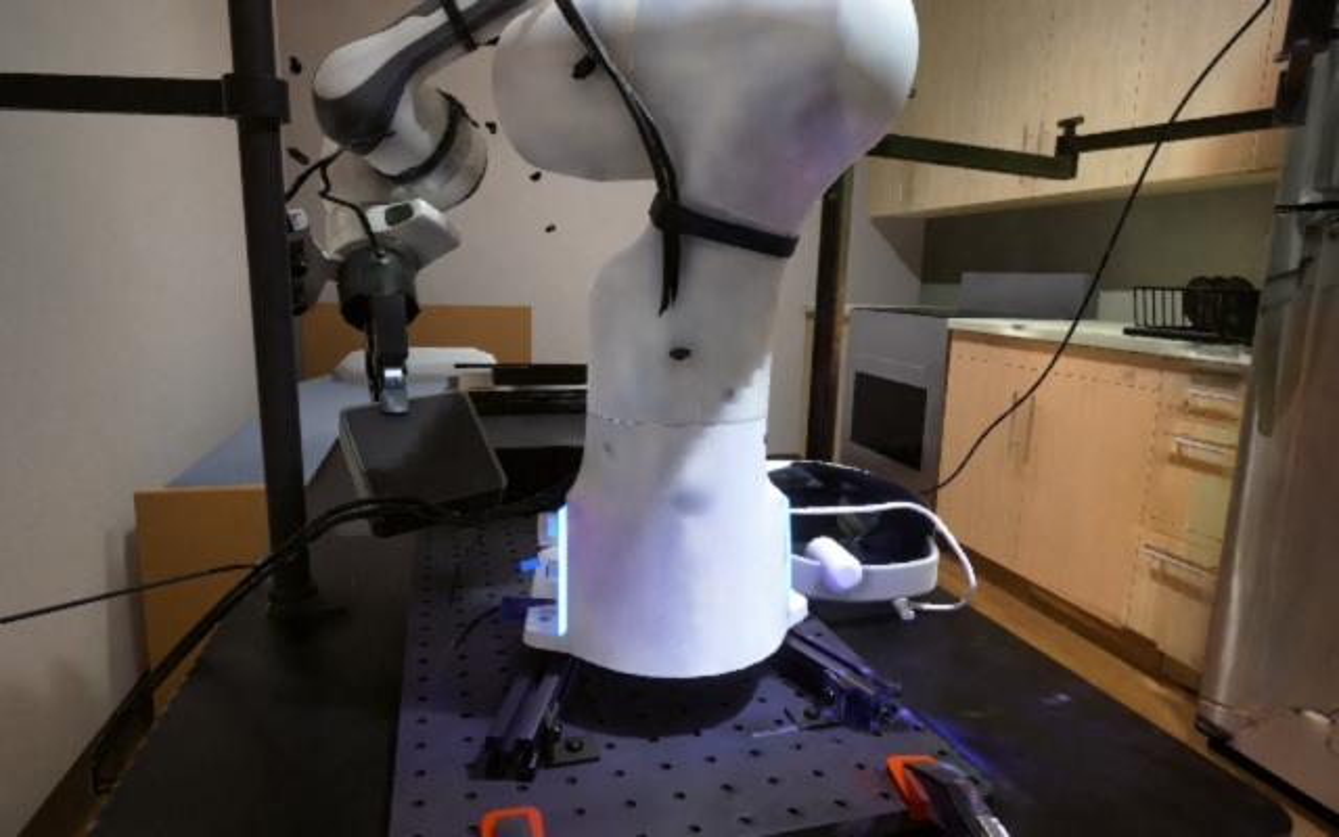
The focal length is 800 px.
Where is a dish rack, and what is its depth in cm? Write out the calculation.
Pixel: (1229, 325)
Opposite edges: (1191, 341), (1193, 287)
Apparent span = sqrt((1193 - 1191)^2 + (341 - 287)^2) = 54 px
Physical span: about 13.1 cm
Distance from the camera = focal length * physical span / apparent span = 800 * 13.1 / 54 = 194.1 cm
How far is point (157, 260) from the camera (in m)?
1.899
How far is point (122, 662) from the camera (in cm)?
166.2
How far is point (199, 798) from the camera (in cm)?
41.6
